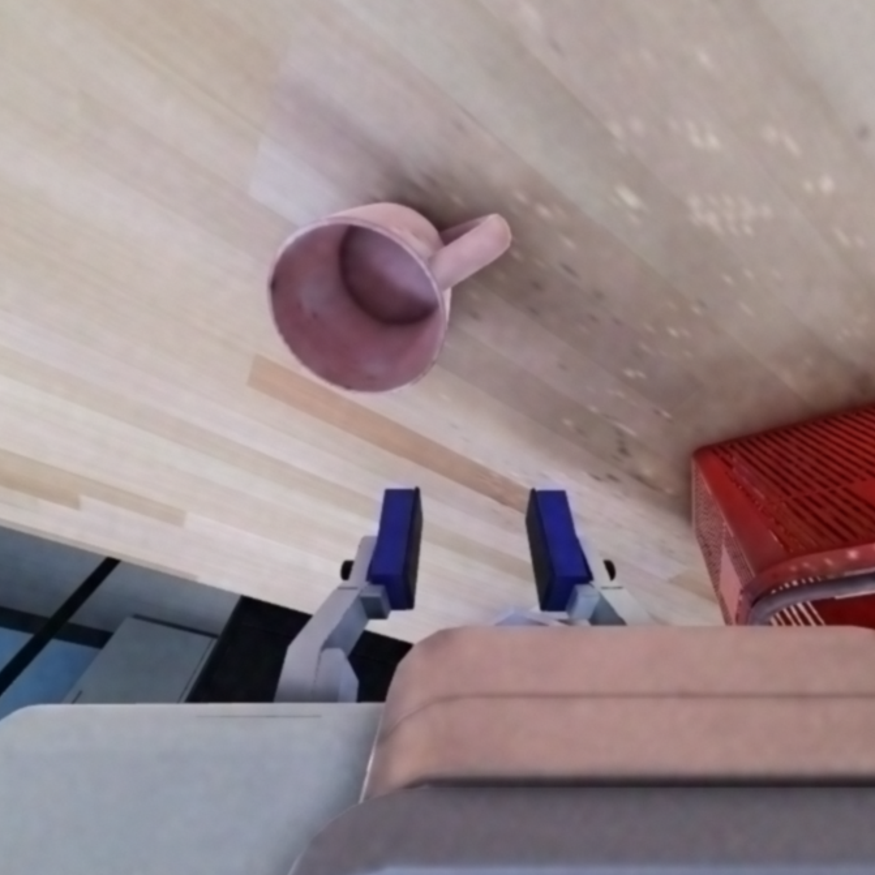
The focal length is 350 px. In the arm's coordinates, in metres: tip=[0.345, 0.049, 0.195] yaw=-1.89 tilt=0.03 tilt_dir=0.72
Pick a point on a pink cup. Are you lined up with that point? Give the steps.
Pink cup: pixel (374, 309)
Going straight down, the gripper lands at: (472, 333)
Error right in the image ≈ -0.069 m
Error up in the image ≈ 0.018 m
Image right, in the arm's axes = (cos(yaw), sin(yaw)) = (cos(-1.89), sin(-1.89)) = (-0.314, -0.949)
Image up, in the arm's axes = (-sin(yaw), cos(yaw)) = (0.949, -0.314)
Move = error right · image right + error up · image up = -0.069 · (-0.314, -0.949) + 0.018 · (0.949, -0.314) = (0.039, 0.060) m
New position = tip + move = (0.345, 0.049) + (0.039, 0.060) = (0.384, 0.109) m
Length of the move = √(0.039² + 0.060²) = 0.072 m
Lined up (within 0.02 m)? 0.072 ≥ 0.02, so no
